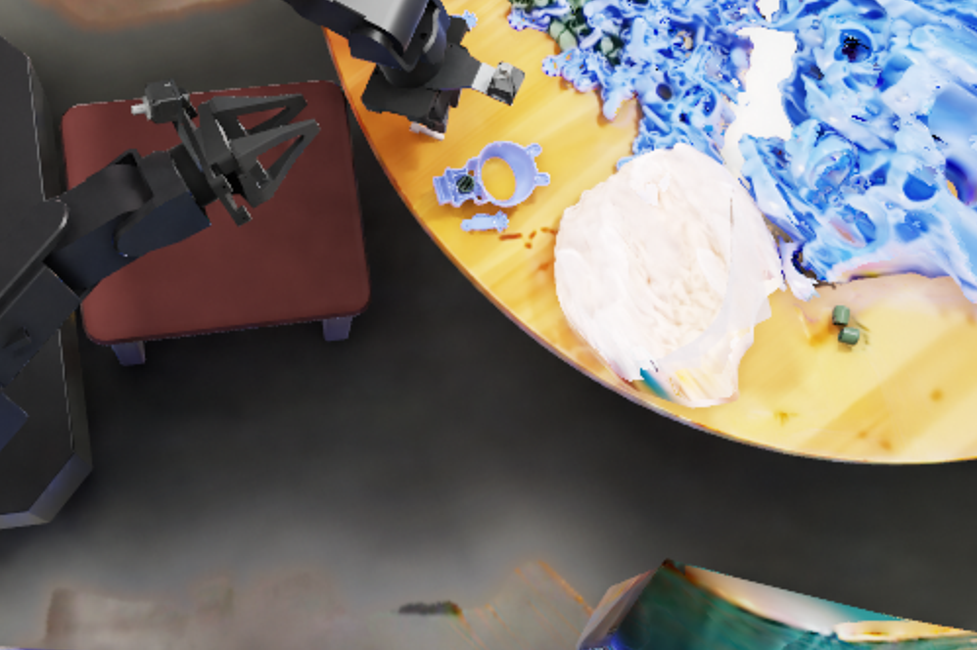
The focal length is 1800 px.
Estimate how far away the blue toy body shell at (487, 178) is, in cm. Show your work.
True size ≈ 10.0 cm
Edge pixels: (437, 194), (536, 163)
Size in the image = sqrt((536 - 437)^2 + (194 - 163)^2) = 104 px
Distance = focal length * true size / size in the image = 1800 * 10.0 / 104 = 173.1 cm
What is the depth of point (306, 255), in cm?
212.4
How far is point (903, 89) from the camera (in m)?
1.623
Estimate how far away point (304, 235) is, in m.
2.126
